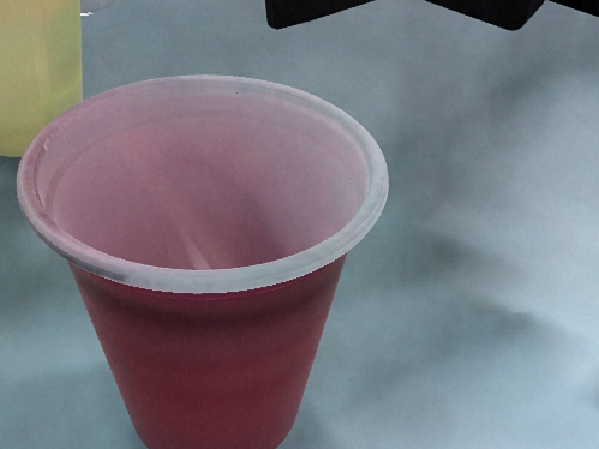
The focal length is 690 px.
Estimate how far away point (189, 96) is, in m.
0.17
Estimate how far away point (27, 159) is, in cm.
13.7
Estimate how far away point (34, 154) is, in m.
0.14
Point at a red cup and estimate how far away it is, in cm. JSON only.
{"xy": [169, 251], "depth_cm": 18.9}
